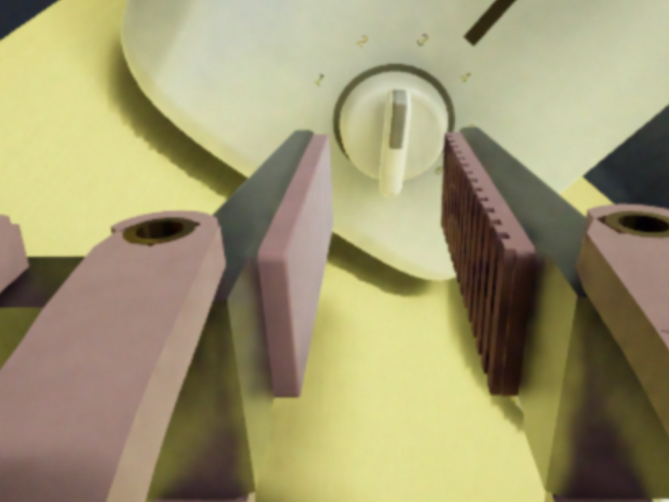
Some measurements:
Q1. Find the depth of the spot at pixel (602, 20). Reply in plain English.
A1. It's roughly 4.4 inches from the lens.

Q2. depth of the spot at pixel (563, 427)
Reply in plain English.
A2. Depth: 1.9 inches.

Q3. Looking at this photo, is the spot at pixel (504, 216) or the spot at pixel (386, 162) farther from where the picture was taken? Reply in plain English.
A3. The spot at pixel (386, 162), by depth.

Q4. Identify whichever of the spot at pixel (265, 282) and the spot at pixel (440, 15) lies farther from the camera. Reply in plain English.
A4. The spot at pixel (440, 15) is the farther one.

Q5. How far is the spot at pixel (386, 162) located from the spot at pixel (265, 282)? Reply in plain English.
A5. Just about 2.7 inches.

